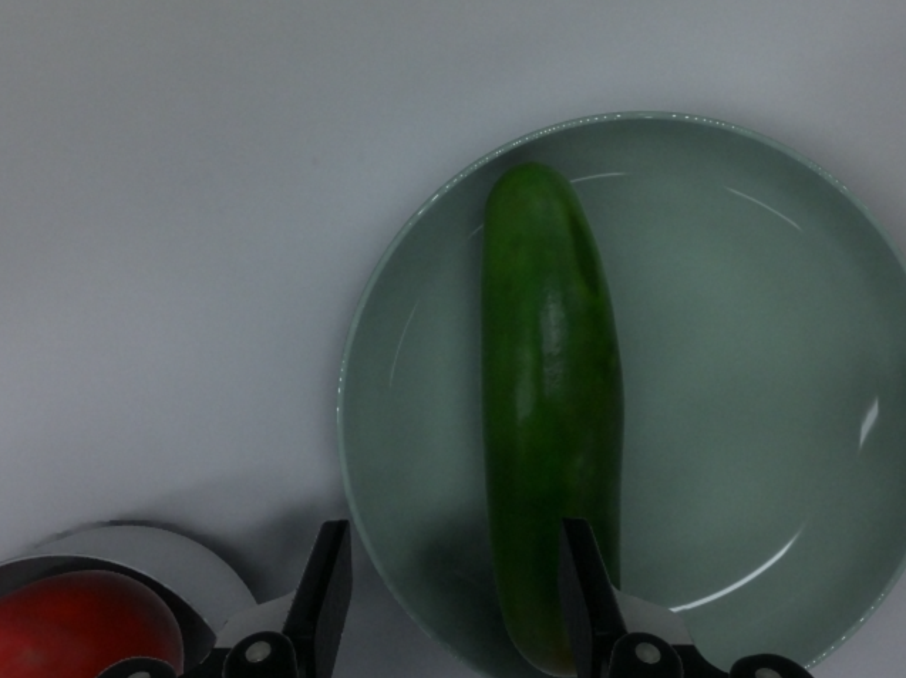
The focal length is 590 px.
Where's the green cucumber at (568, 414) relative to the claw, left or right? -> right
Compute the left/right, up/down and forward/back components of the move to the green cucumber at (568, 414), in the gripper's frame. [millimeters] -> right by 33 millimeters / up by 24 millimeters / forward by 26 millimeters
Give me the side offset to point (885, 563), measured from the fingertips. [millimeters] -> right by 142 millimeters
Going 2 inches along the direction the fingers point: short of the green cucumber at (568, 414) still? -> no
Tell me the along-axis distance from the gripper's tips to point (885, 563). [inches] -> around 1.4 inches
